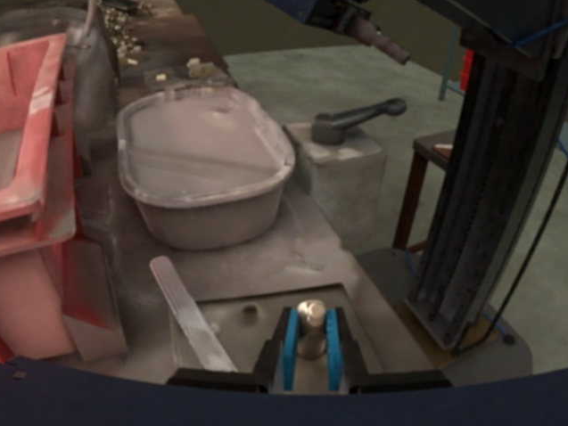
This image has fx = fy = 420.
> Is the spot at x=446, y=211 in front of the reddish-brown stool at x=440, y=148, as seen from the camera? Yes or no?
Yes
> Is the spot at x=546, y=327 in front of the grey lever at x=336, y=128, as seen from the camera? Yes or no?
No
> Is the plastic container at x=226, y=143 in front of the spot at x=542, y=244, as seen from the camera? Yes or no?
Yes
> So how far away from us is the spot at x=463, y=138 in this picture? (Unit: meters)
~0.576 meters
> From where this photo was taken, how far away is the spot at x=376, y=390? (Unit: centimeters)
~9.3 centimeters
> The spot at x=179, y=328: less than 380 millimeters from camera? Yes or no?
Yes
